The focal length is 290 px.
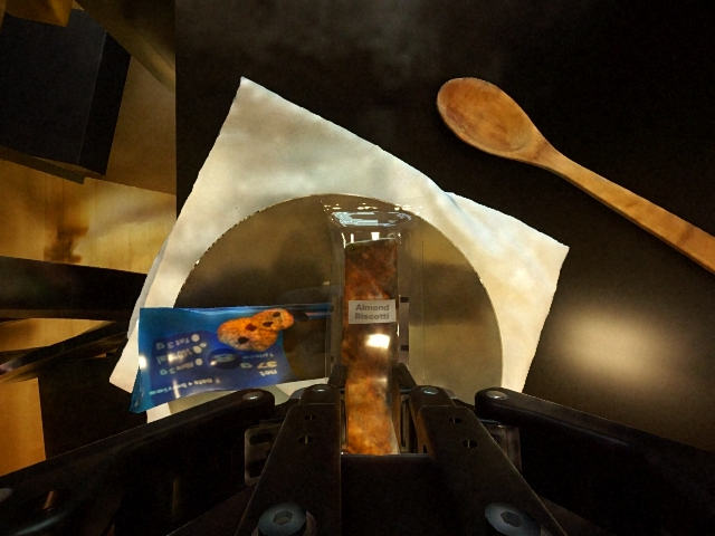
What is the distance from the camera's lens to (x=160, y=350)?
0.434 feet

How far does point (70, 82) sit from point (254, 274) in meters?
1.099

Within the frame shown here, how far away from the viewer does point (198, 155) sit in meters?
0.224

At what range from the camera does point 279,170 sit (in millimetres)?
206

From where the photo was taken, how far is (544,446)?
7.4 centimetres

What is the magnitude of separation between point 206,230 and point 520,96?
256mm

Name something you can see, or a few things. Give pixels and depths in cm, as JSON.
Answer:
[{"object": "blue snack packet", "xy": [179, 350], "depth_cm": 13.5}, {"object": "brown spoon", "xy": [512, 128], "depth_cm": 22.0}]

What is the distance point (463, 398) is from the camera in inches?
6.09

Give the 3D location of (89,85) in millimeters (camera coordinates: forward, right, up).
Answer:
(798, -742, 507)

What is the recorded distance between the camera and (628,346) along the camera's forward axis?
221mm

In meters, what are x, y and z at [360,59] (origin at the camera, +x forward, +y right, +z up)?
(0.225, 0.002, 0.163)

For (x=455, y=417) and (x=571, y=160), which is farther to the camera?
(x=571, y=160)

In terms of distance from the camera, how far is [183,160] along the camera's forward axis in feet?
0.735

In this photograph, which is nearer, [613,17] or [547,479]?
[547,479]

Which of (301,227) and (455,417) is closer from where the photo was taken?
(455,417)

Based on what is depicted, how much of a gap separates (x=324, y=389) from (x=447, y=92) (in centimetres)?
22.5

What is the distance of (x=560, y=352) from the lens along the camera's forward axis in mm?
221

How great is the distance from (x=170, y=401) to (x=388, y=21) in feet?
0.967
